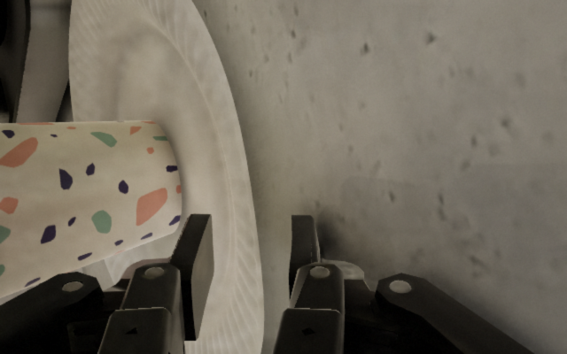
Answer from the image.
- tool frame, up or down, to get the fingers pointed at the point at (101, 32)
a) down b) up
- b
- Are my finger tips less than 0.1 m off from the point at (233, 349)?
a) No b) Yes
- b
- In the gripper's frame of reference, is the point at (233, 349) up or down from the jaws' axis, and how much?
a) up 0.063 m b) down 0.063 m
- b
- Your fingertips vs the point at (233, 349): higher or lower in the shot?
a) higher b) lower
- a
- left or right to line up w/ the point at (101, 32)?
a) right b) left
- b
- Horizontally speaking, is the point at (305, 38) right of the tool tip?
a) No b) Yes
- b
